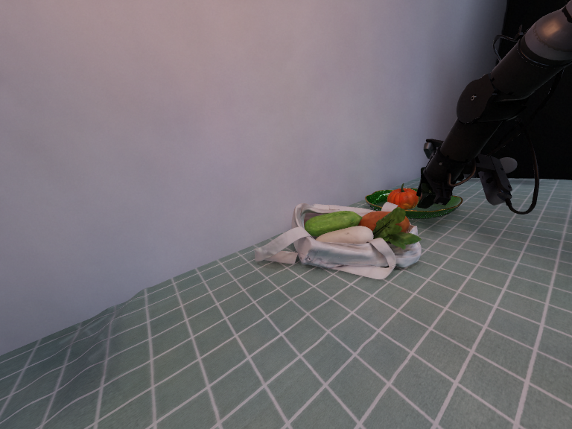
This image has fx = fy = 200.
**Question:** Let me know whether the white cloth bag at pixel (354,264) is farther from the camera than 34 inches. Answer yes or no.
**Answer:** no

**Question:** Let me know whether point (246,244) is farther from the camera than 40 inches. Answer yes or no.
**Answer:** no

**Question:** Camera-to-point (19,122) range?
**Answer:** 10.6 inches

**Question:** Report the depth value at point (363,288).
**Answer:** 13.0 inches

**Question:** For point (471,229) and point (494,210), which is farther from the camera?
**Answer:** point (494,210)

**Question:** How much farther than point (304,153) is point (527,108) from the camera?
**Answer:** 32.6 inches

